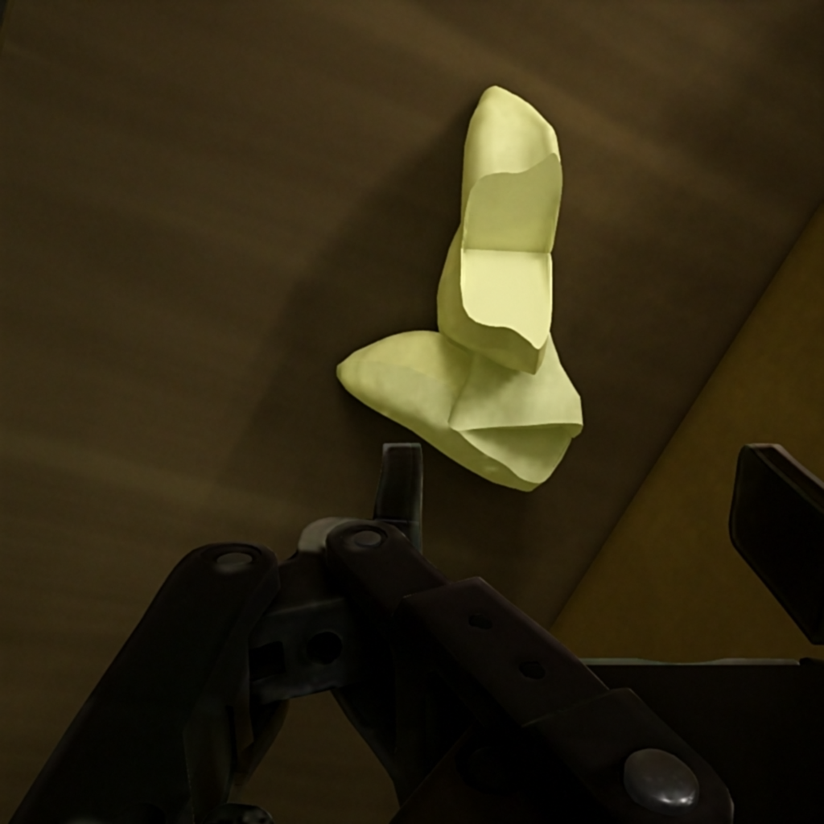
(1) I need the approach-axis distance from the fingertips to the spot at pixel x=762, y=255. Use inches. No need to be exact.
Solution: 5 inches
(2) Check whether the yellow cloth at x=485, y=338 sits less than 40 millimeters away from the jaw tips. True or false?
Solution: false
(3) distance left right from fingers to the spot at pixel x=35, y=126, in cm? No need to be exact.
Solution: left by 13 centimeters
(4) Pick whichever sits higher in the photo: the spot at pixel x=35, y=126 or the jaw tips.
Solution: the spot at pixel x=35, y=126
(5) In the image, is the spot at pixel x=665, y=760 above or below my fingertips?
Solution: below
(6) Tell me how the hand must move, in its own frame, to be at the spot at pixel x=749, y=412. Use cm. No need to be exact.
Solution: right by 9 centimeters; down by 3 centimeters; forward by 12 centimeters
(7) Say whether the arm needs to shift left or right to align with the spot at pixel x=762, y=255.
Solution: right
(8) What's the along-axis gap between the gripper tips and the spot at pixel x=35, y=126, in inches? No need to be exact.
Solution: 3 inches
